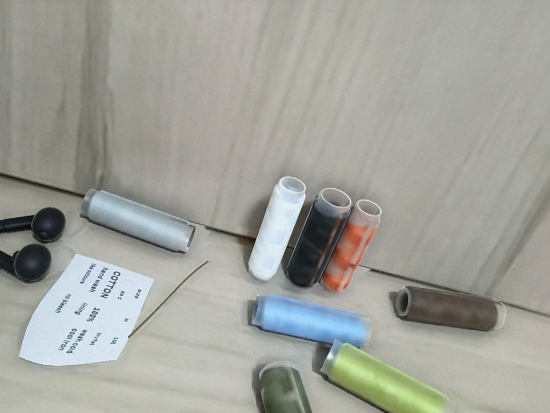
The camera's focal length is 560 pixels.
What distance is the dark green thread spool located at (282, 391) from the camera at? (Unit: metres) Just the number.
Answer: 0.237
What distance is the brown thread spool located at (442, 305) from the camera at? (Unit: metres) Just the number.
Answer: 0.314
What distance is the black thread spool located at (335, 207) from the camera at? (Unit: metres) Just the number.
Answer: 0.284
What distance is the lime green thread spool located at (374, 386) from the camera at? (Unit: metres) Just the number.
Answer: 0.257
